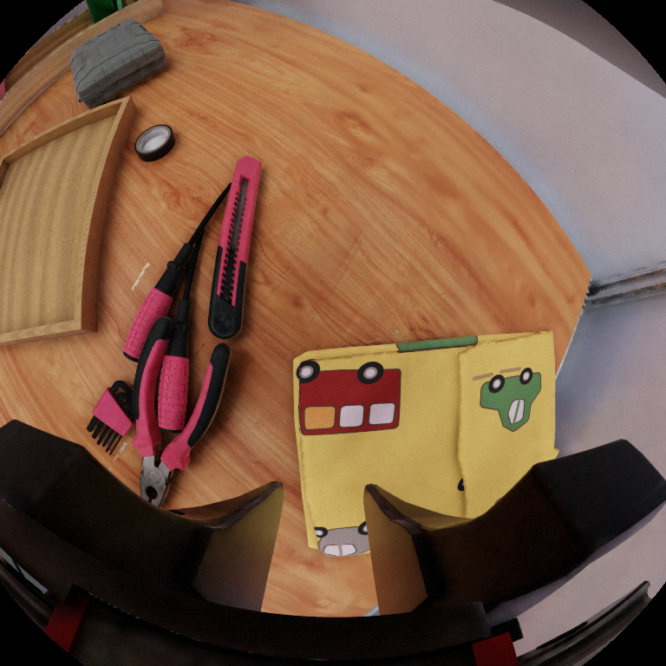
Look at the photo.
> Tell which is farther away: the spot at pixel x=506, y=282 or the spot at pixel x=278, y=241.
A. the spot at pixel x=506, y=282
B. the spot at pixel x=278, y=241
A.
> Check: the spot at pixel x=602, y=421 nearer than 53 centimetres to camera?
A. No
B. Yes
B.
> does the spot at pixel x=355, y=225 sit further than 15 centimetres away from the lens
A. No
B. Yes
B.
> Has the wooden tray wall at x=101, y=185 got more than 10 centimetres of space between it and the camera?
A. No
B. Yes
B.
> Is distance camera to the grey tool case at x=159, y=60 smaller than 11 centimetres?
A. Yes
B. No
B.
> Work out how far the spot at pixel x=303, y=334 is from the camera's viewpoint.
A. 14.0 centimetres
B. 21.5 centimetres
B.
